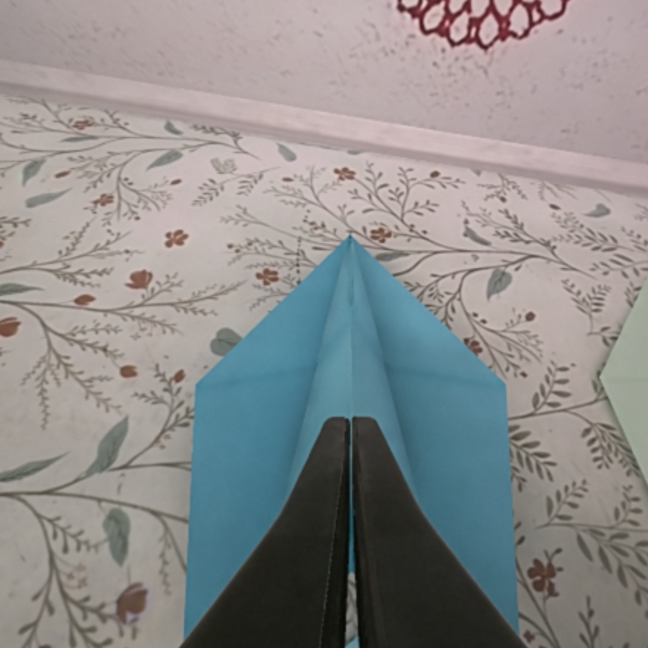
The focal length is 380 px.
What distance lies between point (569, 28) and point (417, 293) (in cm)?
24.7

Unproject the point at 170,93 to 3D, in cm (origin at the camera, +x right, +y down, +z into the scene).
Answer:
(-15.4, -23.7, 38.3)

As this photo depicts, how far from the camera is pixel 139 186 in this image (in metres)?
0.30

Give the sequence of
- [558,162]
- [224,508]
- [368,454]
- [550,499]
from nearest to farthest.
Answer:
[368,454]
[224,508]
[550,499]
[558,162]

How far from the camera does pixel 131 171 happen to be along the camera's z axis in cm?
31.1

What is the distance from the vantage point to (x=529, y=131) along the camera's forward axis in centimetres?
34.0

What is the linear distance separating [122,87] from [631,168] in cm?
51.6

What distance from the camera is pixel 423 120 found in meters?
0.35

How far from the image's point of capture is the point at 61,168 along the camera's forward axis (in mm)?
311

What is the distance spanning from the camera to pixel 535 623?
0.544ft

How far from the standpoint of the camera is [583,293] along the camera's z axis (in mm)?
256

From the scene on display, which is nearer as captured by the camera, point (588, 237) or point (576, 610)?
point (576, 610)

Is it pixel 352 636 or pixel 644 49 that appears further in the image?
pixel 644 49

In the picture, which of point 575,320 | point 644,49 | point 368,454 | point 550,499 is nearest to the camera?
point 368,454

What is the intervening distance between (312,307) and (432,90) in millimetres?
261

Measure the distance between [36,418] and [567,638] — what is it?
0.859 ft

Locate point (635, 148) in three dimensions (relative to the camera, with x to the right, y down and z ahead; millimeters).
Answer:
(296, -168, 330)

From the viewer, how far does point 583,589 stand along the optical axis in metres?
0.17

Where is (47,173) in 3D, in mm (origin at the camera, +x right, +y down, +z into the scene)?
(-214, -121, 307)

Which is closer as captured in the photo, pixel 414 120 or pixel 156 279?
pixel 156 279

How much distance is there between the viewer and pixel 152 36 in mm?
341

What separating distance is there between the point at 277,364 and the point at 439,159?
279 mm

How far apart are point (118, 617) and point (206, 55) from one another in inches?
16.07
